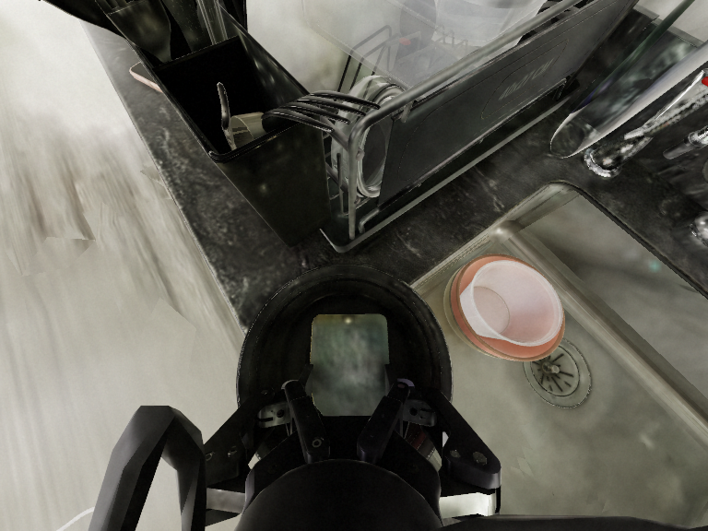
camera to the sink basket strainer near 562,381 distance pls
0.365 m.

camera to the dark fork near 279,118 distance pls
0.099 m.

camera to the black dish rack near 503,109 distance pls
0.205 m.

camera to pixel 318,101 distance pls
0.078 m.

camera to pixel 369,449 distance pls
0.092 m.

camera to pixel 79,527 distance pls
0.794 m.

